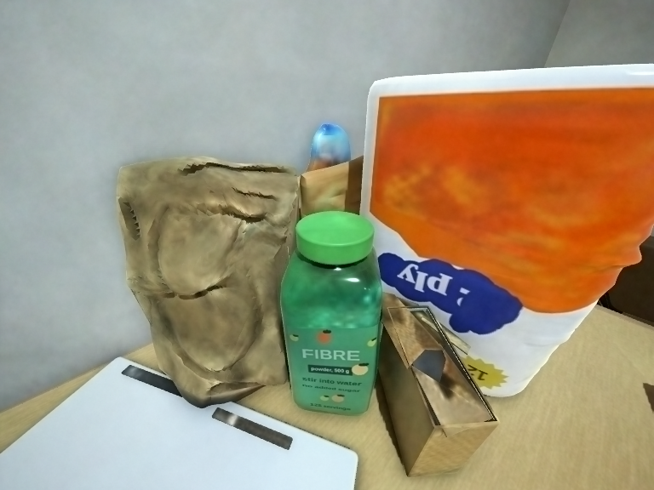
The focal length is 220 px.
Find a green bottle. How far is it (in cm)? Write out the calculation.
Location: (312, 304)
Opposite edges: (283, 330), (380, 330)
Size in the image = 380 - 283 = 97 px
Real size ≈ 7.3 cm
Depth = focal length · real size / size in the image = 220 · 7.3 / 97 = 16.6 cm
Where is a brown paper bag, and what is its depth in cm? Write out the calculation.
Location: (239, 234)
Opposite edges: (208, 156), (208, 405)
Size in the image = 405 - 156 = 249 px
Real size ≈ 23.3 cm
Depth = focal length · real size / size in the image = 220 · 23.3 / 249 = 20.6 cm
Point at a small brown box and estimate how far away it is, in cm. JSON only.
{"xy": [428, 433], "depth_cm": 14.9}
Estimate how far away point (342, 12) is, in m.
0.286
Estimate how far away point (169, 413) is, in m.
0.217
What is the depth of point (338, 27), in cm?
29.0
